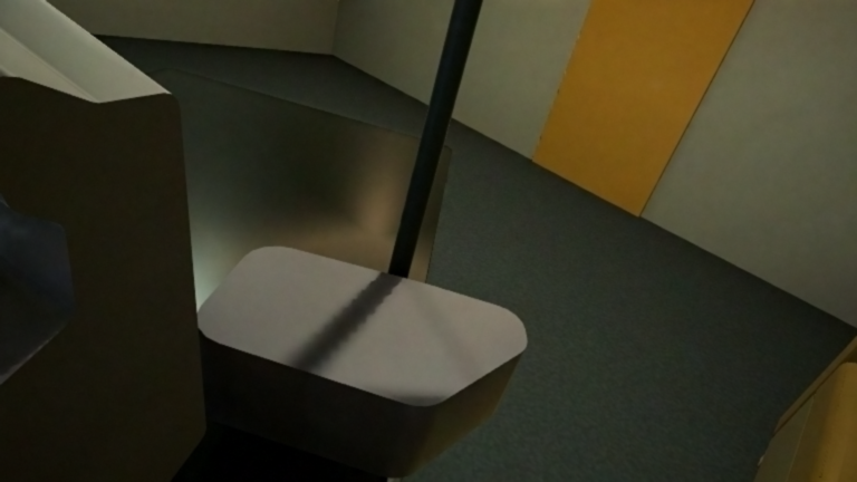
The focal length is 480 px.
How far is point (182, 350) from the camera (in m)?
0.202
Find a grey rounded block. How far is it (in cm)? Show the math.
Position in the image: (419, 355)
Endpoints: (322, 457), (379, 271)
Size in the image = sqrt((379 - 322)^2 + (457 - 271)^2) = 195 px
Real size: about 12.7 cm
Depth = focal length * real size / size in the image = 480 * 12.7 / 195 = 31.3 cm
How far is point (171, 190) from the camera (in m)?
0.161
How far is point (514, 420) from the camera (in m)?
1.380
